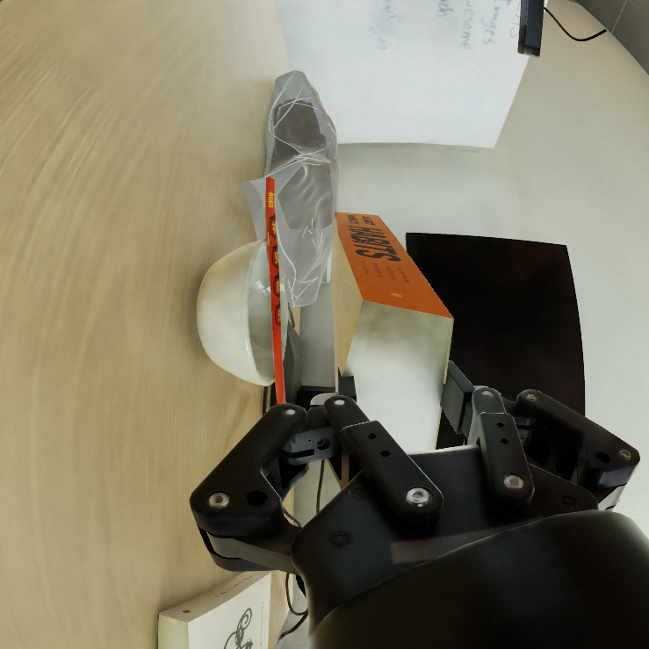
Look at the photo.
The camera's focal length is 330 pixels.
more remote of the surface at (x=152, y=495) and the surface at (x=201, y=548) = surface at (x=201, y=548)
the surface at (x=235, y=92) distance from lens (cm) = 32.1
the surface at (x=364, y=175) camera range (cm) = 88.4
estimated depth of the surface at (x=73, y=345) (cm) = 13.7
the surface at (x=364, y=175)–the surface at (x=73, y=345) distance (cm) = 90.0
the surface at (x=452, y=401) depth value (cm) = 14.1
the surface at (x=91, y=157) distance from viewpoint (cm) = 13.7
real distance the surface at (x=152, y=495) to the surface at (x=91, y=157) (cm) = 22.2
